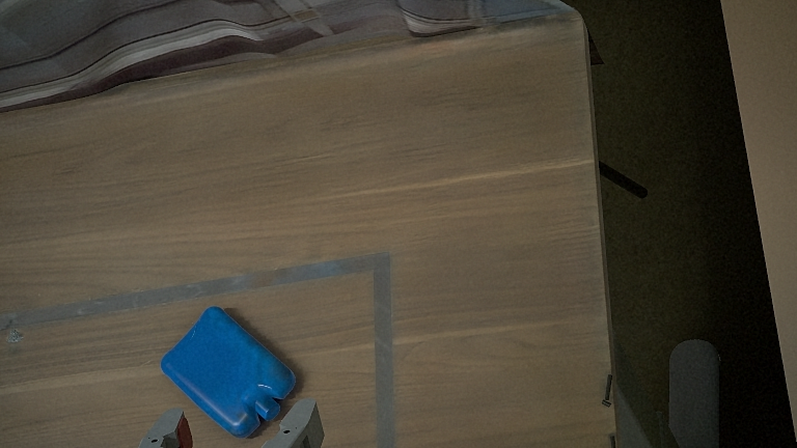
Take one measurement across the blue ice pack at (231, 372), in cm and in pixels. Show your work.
True size ≈ 8.8 cm
Endpoints: (200, 407), (258, 342)
Apparent size = √((258 - 200)² + (407 - 342)²) = 87 px
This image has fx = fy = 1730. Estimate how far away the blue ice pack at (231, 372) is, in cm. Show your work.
Depth = focal length · true size / apparent size = 1730 · 8.8 / 87 = 175.0 cm
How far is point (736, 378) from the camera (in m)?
2.52
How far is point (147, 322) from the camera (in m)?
1.83
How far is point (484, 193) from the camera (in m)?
1.78
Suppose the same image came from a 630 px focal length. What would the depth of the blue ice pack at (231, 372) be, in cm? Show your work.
Depth = focal length · true size / apparent size = 630 · 8.8 / 87 = 63.7 cm
